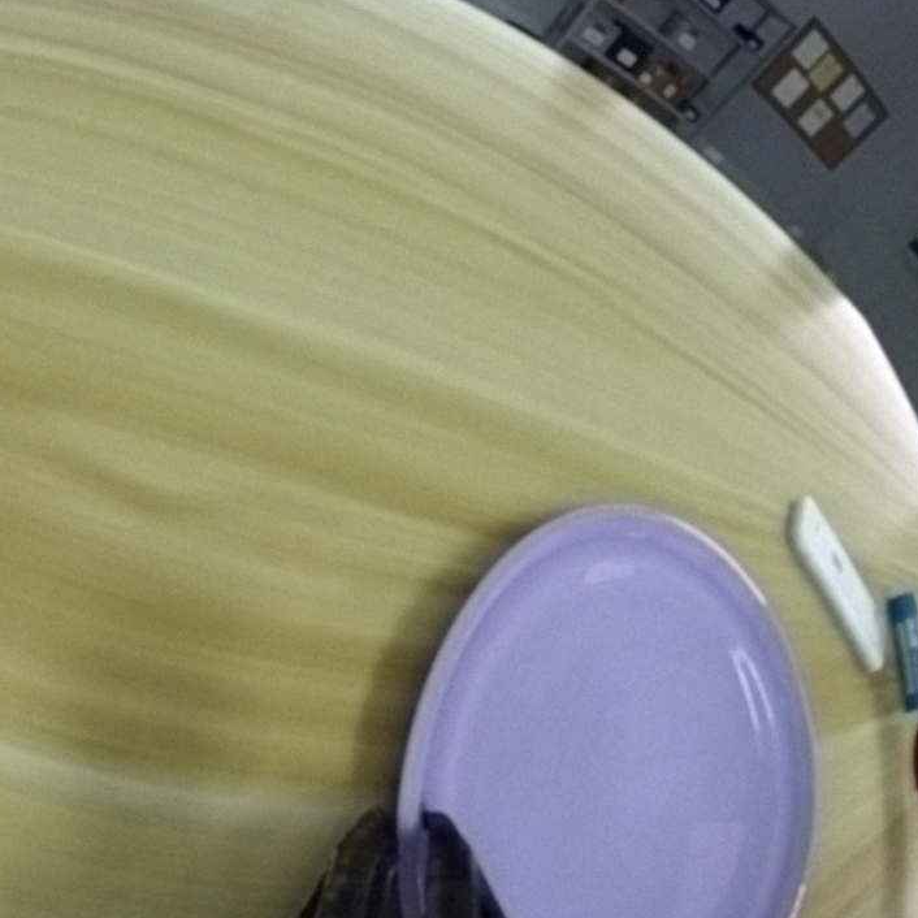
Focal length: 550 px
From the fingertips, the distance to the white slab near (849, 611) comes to thirty-one centimetres.
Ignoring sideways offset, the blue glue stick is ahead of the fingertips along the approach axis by seventeen centimetres.
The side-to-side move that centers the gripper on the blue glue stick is thirty-eight centimetres to the right.
